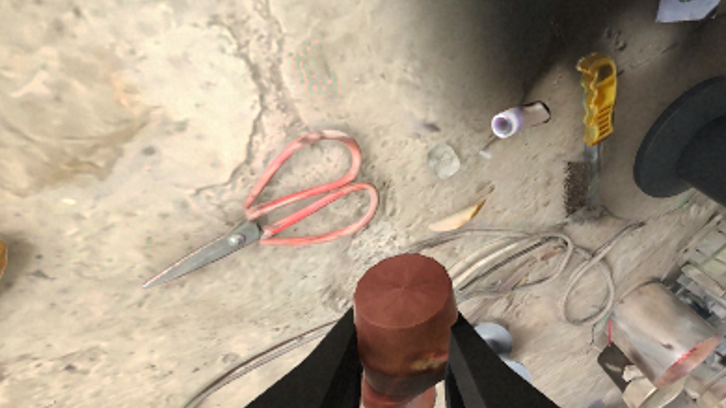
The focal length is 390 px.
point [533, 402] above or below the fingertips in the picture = below
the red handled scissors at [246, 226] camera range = 0.300 metres
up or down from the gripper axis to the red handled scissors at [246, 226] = down
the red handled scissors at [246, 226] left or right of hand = left
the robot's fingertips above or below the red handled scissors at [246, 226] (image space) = below
